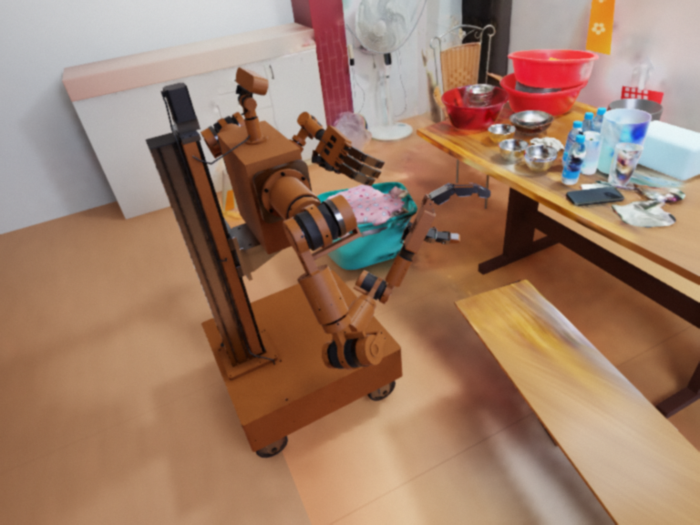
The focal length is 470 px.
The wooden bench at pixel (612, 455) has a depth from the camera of 114 centimetres.
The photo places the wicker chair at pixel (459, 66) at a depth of 286 centimetres.
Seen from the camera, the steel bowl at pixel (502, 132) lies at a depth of 209 centimetres.
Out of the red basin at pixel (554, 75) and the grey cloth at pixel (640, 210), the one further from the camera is the red basin.
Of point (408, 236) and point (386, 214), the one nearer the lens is point (408, 236).
